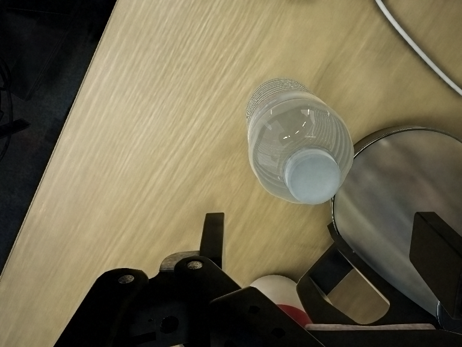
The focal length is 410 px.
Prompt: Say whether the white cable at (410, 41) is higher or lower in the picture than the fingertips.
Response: higher

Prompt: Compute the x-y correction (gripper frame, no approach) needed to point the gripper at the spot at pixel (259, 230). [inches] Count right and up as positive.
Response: [-0.4, -4.8]

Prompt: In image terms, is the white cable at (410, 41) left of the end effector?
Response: no

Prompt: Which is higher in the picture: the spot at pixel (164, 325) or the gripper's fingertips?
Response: the gripper's fingertips

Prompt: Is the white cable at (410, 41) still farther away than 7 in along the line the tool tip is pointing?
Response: yes

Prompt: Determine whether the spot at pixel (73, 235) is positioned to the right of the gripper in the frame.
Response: no

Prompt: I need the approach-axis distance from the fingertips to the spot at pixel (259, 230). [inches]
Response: 9.3

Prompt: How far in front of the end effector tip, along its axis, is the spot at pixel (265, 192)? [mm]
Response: 237

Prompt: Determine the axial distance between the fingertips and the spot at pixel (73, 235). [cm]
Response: 23.7

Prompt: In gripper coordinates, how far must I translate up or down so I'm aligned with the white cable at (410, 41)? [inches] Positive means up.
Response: 2.6

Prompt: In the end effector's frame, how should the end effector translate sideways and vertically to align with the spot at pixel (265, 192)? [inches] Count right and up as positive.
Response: [-0.2, -3.1]

